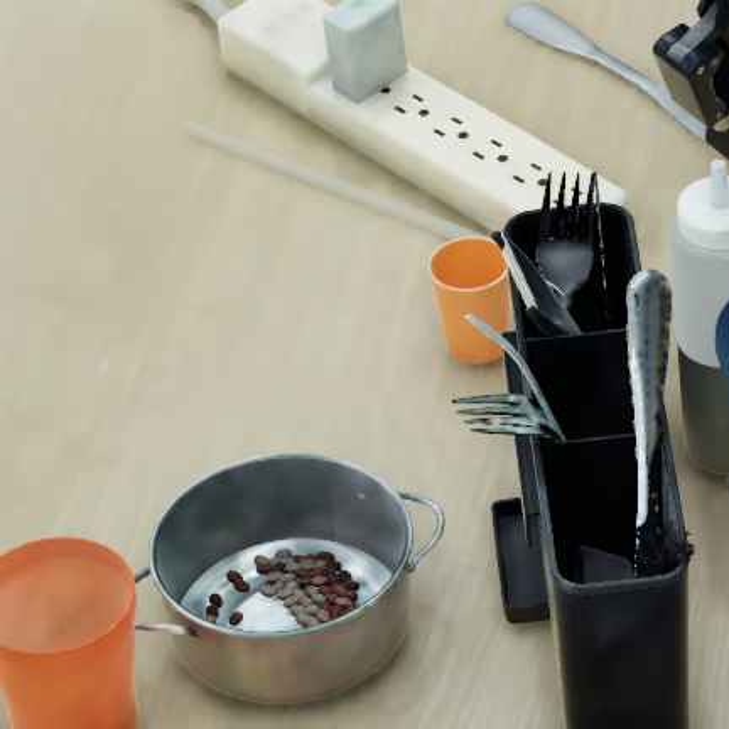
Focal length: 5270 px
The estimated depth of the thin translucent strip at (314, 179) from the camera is 2.7 meters.
